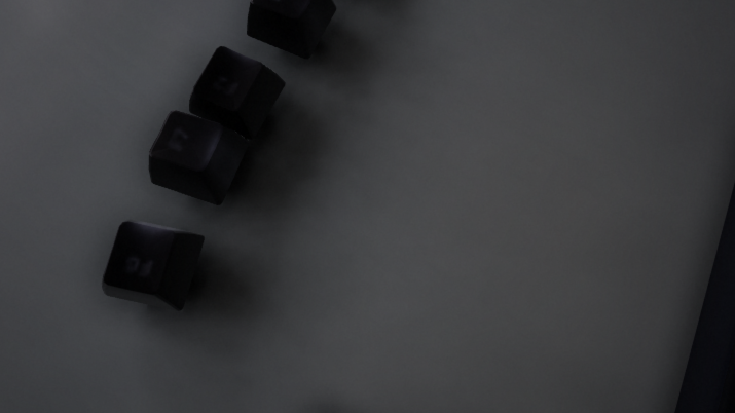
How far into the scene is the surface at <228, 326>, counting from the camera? 0.143m or so.
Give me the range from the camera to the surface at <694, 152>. It's 0.162m away.
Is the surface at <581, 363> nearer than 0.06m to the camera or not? no
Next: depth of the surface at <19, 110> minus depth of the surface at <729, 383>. About 0.034m further away.
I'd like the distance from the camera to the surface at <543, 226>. 0.154m or so.
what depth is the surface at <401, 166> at Approximately 0.157m.
